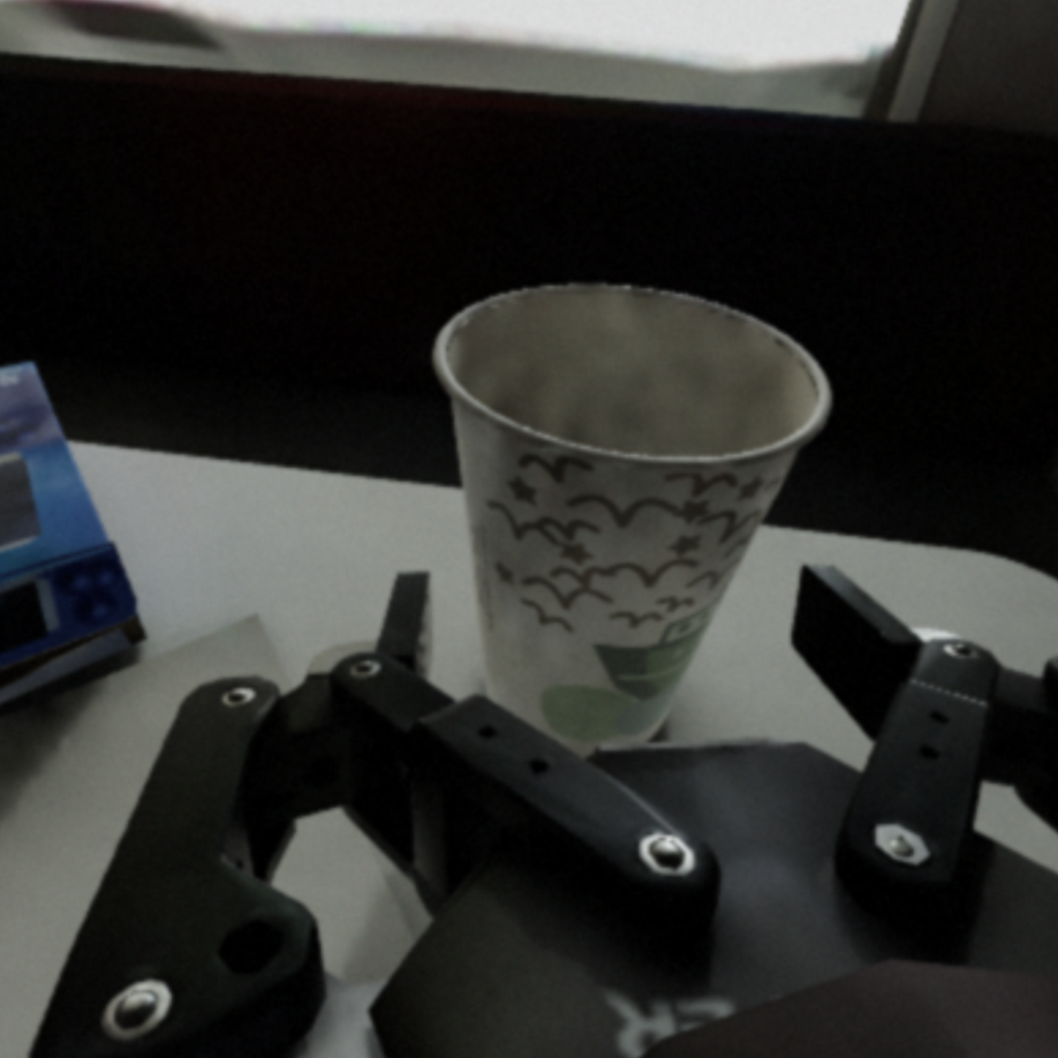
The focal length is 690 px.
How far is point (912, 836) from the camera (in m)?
0.075
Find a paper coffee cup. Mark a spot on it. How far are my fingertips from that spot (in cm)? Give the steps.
Where the fingertips would meet: at (607, 585), depth: about 17.4 cm
Paper coffee cup: at (613, 605), depth: about 15.3 cm
Ahead = object depth - fingertip depth = 15.3 - 17.4 = -2.1 cm
Right of the fingertips: about -0.1 cm
Down from the fingertips: about 0.3 cm
Straight-line distance = sqrt(ahead^2 + right^2 + down^2) = sqrt((-2.1)^2 + (-0.1)^2 + 0.3^2) = 2.1 cm
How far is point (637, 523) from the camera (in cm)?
13.5
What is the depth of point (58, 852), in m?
0.172
